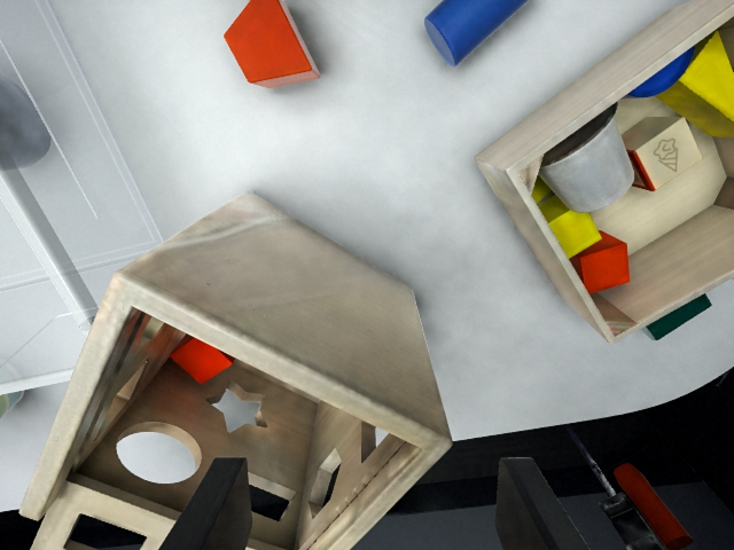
From the camera, how far is the toy block at (661, 140)?
=> Roughly 204 mm.
Find out if the wooden shape sorter at (321, 355) is farther than 73 mm from the camera
Yes or no?
=> Yes.
Give me the range from the camera to the red block at (260, 33).
=> Roughly 176 mm.
Give me the depth of the point at (604, 221).
=> Roughly 254 mm.
What's the camera depth reading for the point at (194, 413)?
=> Roughly 239 mm.
